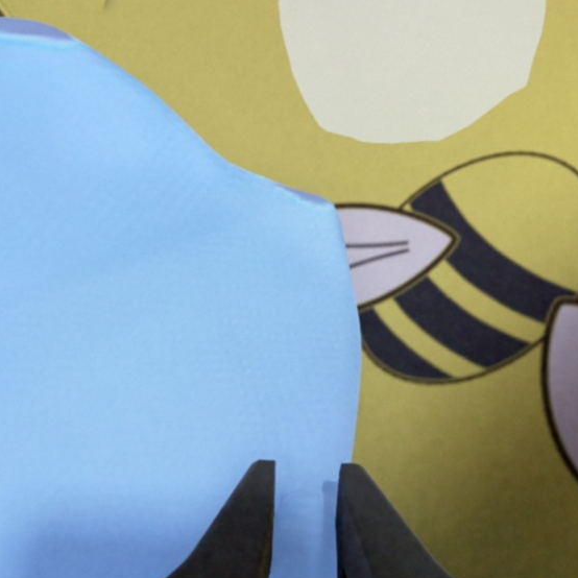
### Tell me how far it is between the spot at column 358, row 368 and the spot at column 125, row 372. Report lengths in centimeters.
~4.1 cm.

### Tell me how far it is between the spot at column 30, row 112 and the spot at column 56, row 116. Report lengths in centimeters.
~0.4 cm.

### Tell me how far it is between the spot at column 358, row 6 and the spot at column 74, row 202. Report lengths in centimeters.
~13.6 cm.

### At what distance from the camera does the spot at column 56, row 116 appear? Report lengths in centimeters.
~14.5 cm.

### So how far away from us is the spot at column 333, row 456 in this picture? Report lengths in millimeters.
~129 mm.

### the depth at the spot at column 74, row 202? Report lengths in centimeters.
~14.1 cm.

